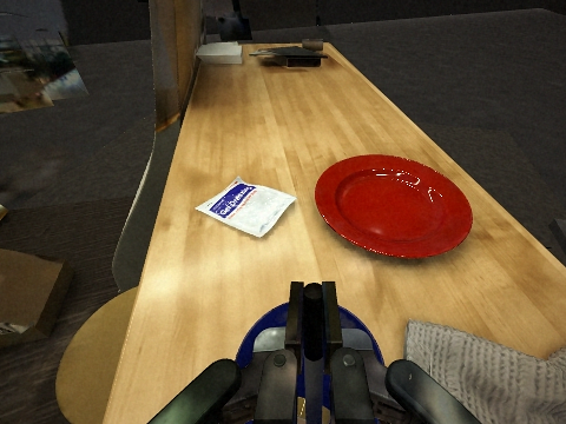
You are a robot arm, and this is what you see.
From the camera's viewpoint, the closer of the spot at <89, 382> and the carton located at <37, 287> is the spot at <89, 382>.
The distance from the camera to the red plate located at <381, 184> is 50.5 cm.
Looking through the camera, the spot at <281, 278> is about 37.3 cm away.
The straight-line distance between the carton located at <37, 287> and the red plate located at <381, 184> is 153.8 cm.
